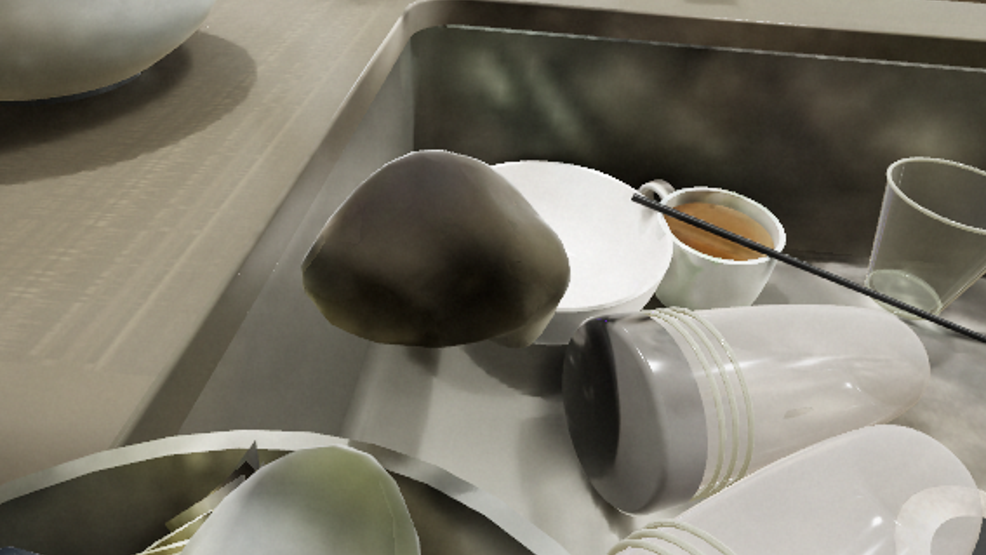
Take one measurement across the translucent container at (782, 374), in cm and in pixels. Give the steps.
Actual span ~ 20.7 cm
Opposite edges: (569, 428), (919, 340)
Span in pixels = sqrt((919 - 569)**2 + (428 - 340)**2) = 361 px
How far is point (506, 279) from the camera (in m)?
0.08
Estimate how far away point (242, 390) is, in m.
0.22
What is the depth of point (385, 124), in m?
0.39
